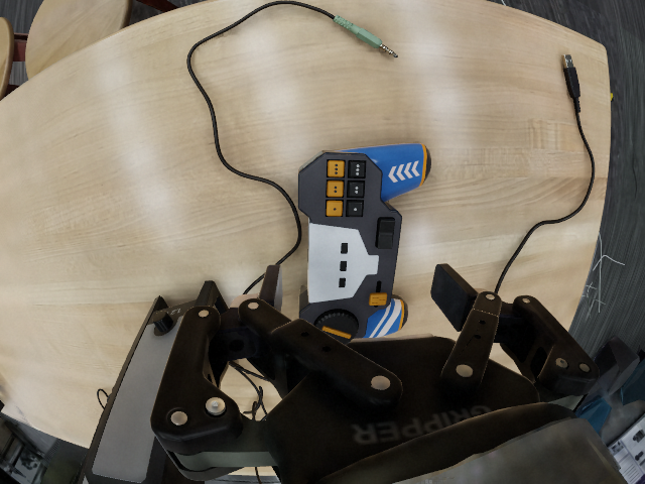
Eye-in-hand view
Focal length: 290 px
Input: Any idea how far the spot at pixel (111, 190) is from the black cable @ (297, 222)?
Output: distance from the spot at pixel (111, 190) to the black cable @ (297, 222) is roughly 15.7 cm
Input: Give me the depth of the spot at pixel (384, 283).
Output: The spot at pixel (384, 283) is at a depth of 19.0 cm.
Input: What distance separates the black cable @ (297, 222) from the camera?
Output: The depth of the black cable @ (297, 222) is 20.1 cm.
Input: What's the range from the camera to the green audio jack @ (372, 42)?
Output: The green audio jack @ (372, 42) sits 16.3 cm from the camera.
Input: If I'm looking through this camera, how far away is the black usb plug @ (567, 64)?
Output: The depth of the black usb plug @ (567, 64) is 16.6 cm.
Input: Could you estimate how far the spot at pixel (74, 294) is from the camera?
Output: Seen from the camera, the spot at pixel (74, 294) lies at a depth of 22.4 cm.
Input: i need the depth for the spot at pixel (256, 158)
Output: The spot at pixel (256, 158) has a depth from the camera of 19.5 cm.
